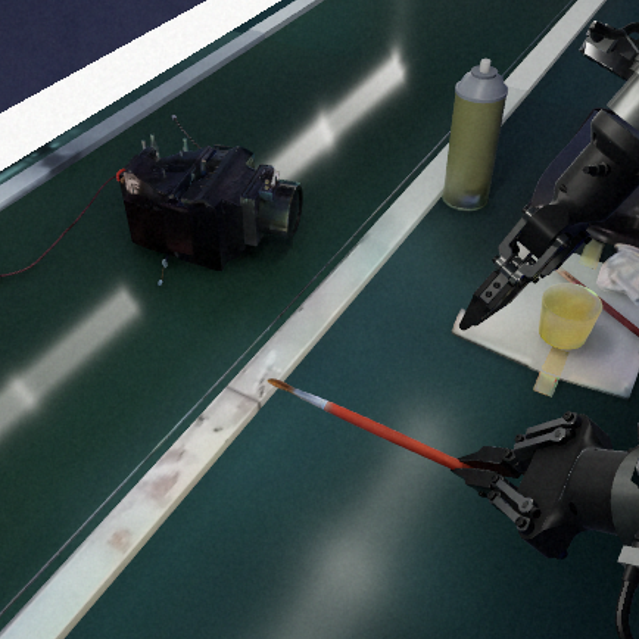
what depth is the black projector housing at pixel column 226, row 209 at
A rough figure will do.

86 centimetres

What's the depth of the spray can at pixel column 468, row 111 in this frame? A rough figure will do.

89 centimetres

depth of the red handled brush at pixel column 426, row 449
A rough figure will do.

56 centimetres

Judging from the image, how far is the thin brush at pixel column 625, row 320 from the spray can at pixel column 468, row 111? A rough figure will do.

31 centimetres

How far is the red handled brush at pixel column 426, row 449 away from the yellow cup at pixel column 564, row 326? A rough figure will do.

28 centimetres

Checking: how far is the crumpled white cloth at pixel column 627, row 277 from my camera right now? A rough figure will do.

85 centimetres

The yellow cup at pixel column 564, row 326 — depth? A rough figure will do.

76 centimetres

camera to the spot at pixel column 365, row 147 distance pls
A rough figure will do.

111 centimetres

